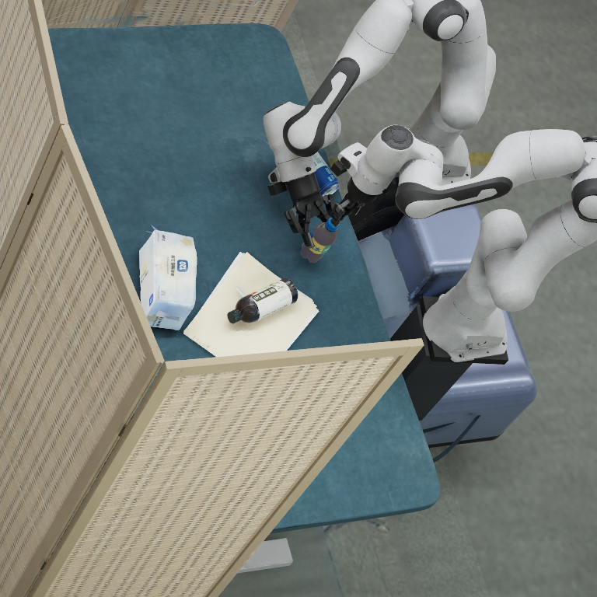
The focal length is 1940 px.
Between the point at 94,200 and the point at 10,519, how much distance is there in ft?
3.25

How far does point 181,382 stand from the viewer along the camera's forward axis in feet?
11.09

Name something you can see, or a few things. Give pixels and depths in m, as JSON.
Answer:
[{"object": "dark brown bottle", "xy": [279, 291], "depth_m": 4.592}, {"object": "small soda bottle", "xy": [324, 240], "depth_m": 4.629}, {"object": "white tissue pack", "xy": [158, 254], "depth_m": 4.477}]

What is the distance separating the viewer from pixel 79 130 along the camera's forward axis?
4.71m

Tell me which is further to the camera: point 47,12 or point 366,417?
point 47,12

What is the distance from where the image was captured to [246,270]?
4667 millimetres

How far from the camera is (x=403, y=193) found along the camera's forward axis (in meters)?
4.29

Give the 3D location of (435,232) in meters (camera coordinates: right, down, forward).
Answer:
(0.347, -0.166, 4.905)

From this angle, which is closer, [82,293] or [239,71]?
[82,293]

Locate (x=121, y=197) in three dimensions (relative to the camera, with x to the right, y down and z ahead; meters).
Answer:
(-0.425, -0.242, 4.657)

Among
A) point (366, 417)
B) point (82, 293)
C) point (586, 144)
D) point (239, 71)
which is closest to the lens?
point (82, 293)

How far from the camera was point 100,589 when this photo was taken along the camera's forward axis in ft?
13.87

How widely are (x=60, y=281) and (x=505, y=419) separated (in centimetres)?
201.1

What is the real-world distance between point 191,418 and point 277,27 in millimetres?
2529

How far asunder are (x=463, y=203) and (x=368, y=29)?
0.48 m

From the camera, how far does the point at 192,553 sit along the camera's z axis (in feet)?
13.76

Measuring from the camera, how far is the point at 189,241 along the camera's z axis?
4528mm

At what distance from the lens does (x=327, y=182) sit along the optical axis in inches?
189.89
